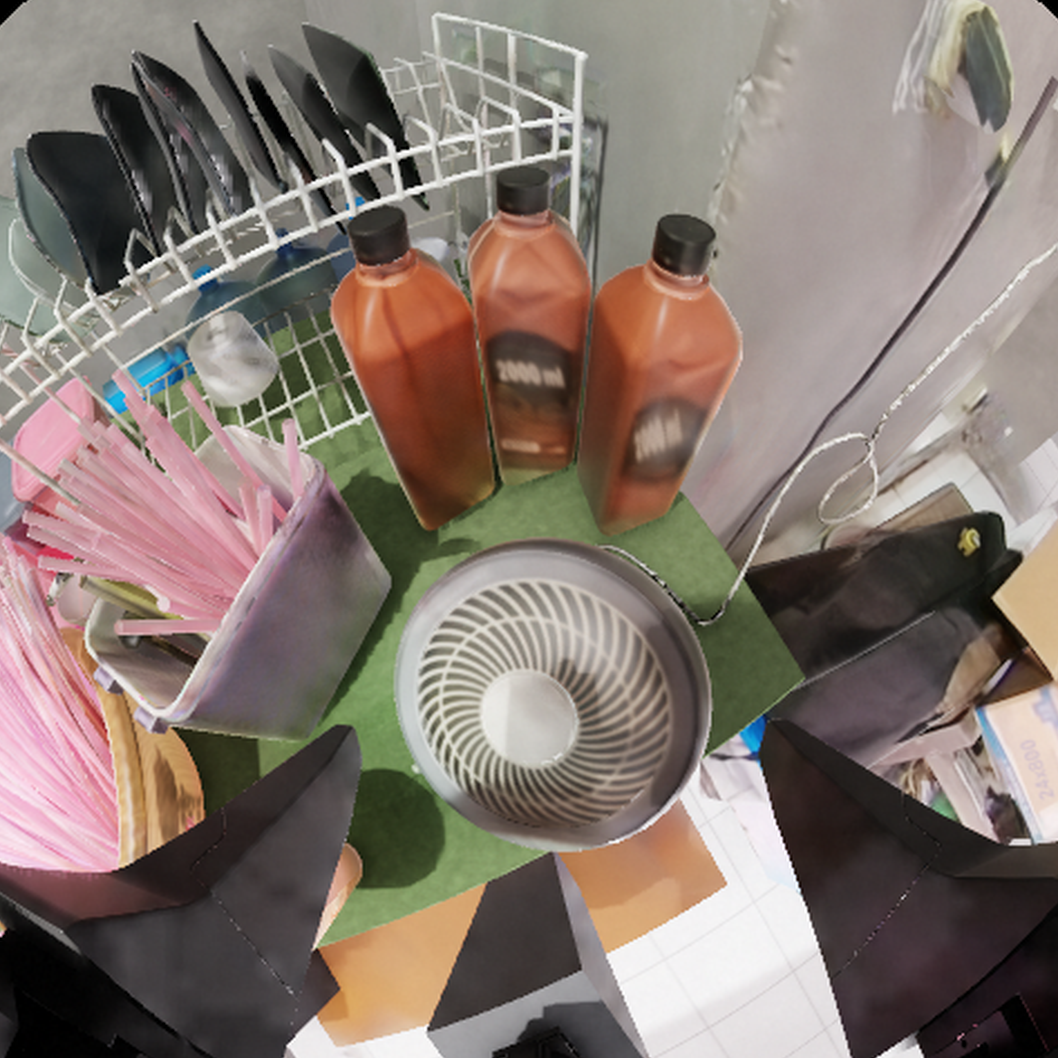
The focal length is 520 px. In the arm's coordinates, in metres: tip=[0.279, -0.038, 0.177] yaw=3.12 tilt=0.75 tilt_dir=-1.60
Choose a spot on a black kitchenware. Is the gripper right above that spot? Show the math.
Black kitchenware: pixel (249, 124)
Going straight down, the gripper lands at: (544, 758)
Error right in the picture ≈ -0.139 m
Error up in the picture ≈ 0.249 m
Picture right, in the arm's axes = (cos(yaw), sin(yaw)) = (cos(3.12), sin(3.12)) = (-1.000, 0.022)
Picture up, in the arm's axes = (-sin(yaw), cos(yaw)) = (-0.022, -1.000)
Move = error right × picture right + error up × picture up = -0.139 × (-1.000, 0.022) + 0.249 × (-0.022, -1.000) = (0.134, -0.252) m
New position = tip + move = (0.279, -0.038) + (0.134, -0.252) = (0.413, -0.290) m
Length of the move = √(0.134² + (-0.252)²) = 0.285 m
Lined up (within 0.02 m)? 0.285 ≥ 0.02, so no
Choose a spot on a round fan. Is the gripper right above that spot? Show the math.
Round fan: pixel (490, 678)
Going straight down, the gripper lands at: (544, 758)
Error right in the picture ≈ -0.030 m
Error up in the picture ≈ 0.045 m
Picture right, in the arm's axes = (cos(yaw), sin(yaw)) = (cos(3.12), sin(3.12)) = (-1.000, 0.022)
Picture up, in the arm's axes = (-sin(yaw), cos(yaw)) = (-0.022, -1.000)
Move = error right × picture right + error up × picture up = -0.030 × (-1.000, 0.022) + 0.045 × (-0.022, -1.000) = (0.029, -0.046) m
New position = tip + move = (0.279, -0.038) + (0.029, -0.046) = (0.308, -0.084) m
Length of the move = √(0.029² + (-0.046)²) = 0.054 m
Lined up (within 0.02 m)? 0.054 ≥ 0.02, so no
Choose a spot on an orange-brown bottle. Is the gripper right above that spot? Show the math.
Orange-brown bottle: pixel (537, 289)
Going straight down, the gripper lands at: (544, 758)
Error right in the picture ≈ -0.002 m
Error up in the picture ≈ 0.240 m
Picture right, in the arm's axes = (cos(yaw), sin(yaw)) = (cos(3.12), sin(3.12)) = (-1.000, 0.022)
Picture up, in the arm's axes = (-sin(yaw), cos(yaw)) = (-0.022, -1.000)
Move = error right × picture right + error up × picture up = -0.002 × (-1.000, 0.022) + 0.240 × (-0.022, -1.000) = (-0.003, -0.240) m
New position = tip + move = (0.279, -0.038) + (-0.003, -0.240) = (0.276, -0.278) m
Length of the move = √((-0.003)² + (-0.240)²) = 0.240 m
Lined up (within 0.02 m)? 0.240 ≥ 0.02, so no
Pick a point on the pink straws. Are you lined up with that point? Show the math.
Pink straws: pixel (126, 490)
Going straight down, the gripper lands at: (544, 758)
Error right in the picture ≈ -0.232 m
Error up in the picture ≈ 0.120 m
Picture right, in the arm's axes = (cos(yaw), sin(yaw)) = (cos(3.12), sin(3.12)) = (-1.000, 0.022)
Picture up, in the arm's axes = (-sin(yaw), cos(yaw)) = (-0.022, -1.000)
Move = error right × picture right + error up × picture up = -0.232 × (-1.000, 0.022) + 0.120 × (-0.022, -1.000) = (0.229, -0.125) m
New position = tip + move = (0.279, -0.038) + (0.229, -0.125) = (0.508, -0.163) m
Length of the move = √(0.229² + (-0.125)²) = 0.261 m
Lined up (within 0.02 m)? 0.261 ≥ 0.02, so no
